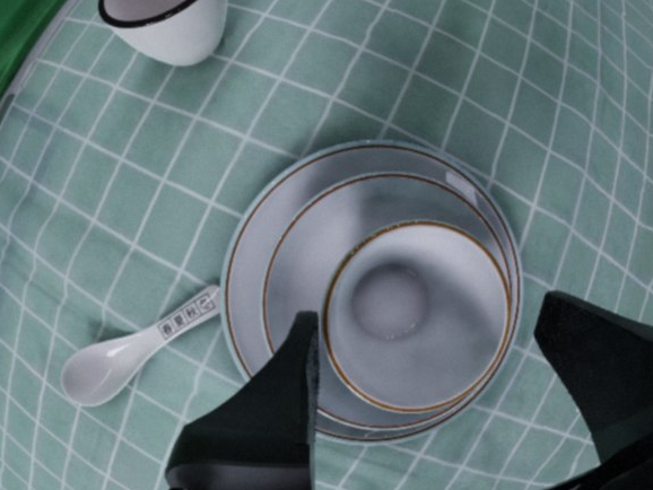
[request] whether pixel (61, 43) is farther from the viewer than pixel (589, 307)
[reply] yes
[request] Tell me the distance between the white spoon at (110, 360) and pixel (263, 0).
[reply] Estimated: 28.2 centimetres.
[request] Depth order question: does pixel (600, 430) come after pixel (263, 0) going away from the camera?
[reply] no
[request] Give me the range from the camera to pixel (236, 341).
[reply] 18.4 centimetres.
